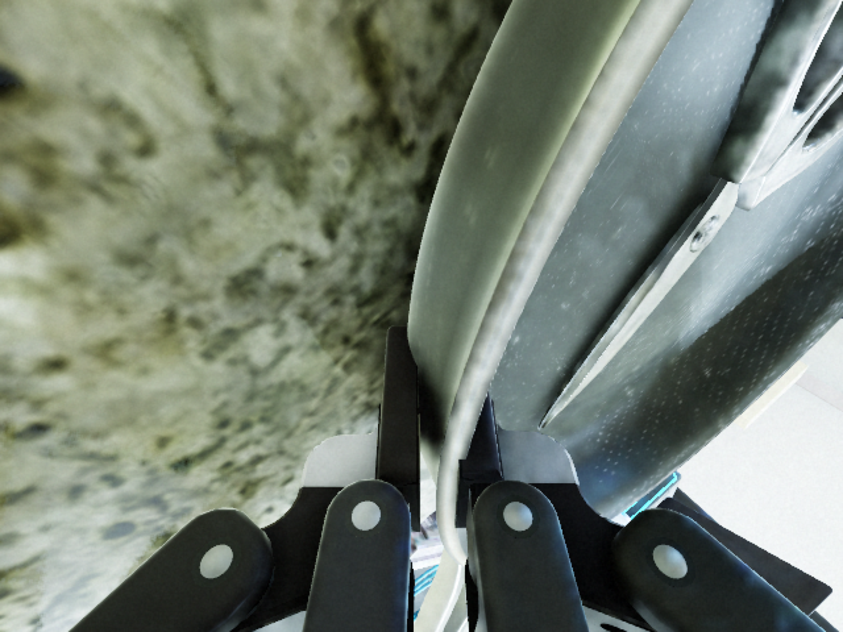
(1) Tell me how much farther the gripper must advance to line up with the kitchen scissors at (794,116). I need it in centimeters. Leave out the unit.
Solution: 6.2
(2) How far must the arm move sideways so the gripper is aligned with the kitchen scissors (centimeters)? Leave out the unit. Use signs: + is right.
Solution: 10.8
